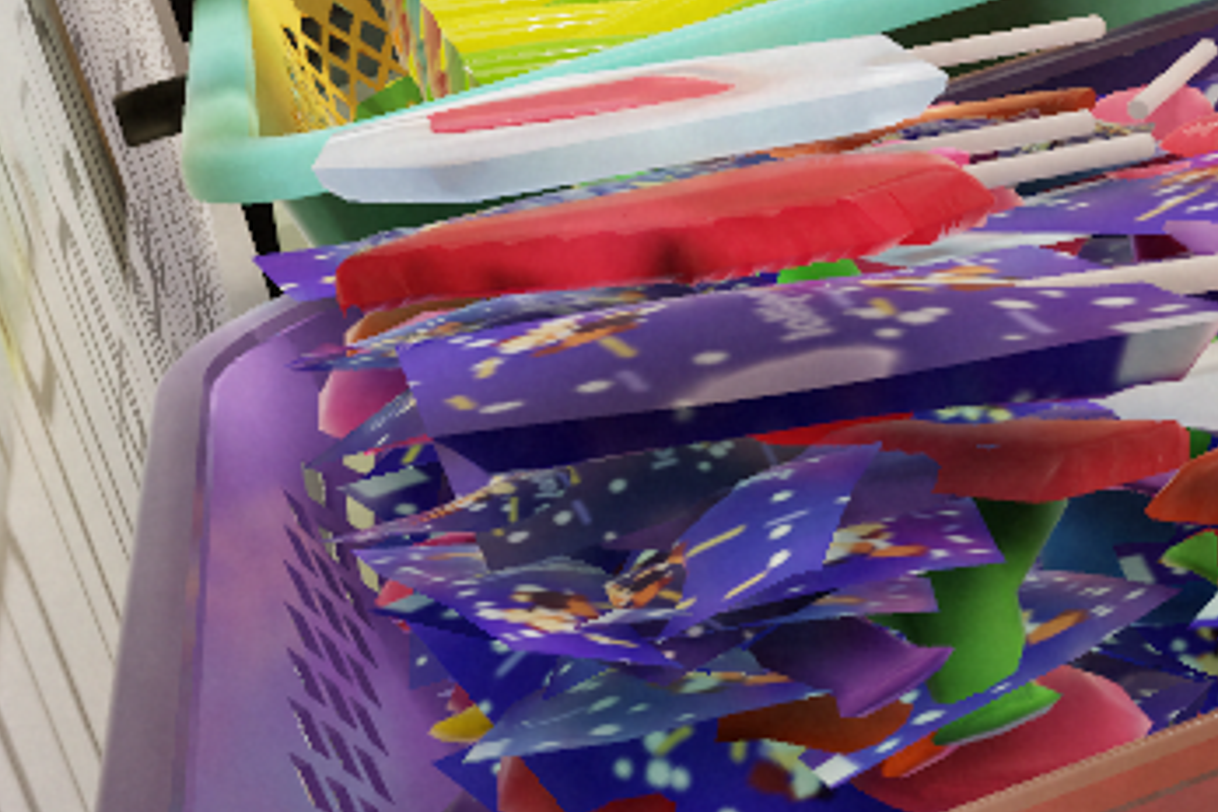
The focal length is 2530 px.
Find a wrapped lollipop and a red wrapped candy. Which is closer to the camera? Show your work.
Wrapped lollipop: at (890, 320), depth ≈ 20.6 cm
Red wrapped candy: at (852, 215), depth ≈ 25.9 cm
Depths: 20.6 < 25.9
Closer: wrapped lollipop
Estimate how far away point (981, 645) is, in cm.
20.3
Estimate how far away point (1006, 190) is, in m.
0.327
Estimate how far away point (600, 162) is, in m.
0.303
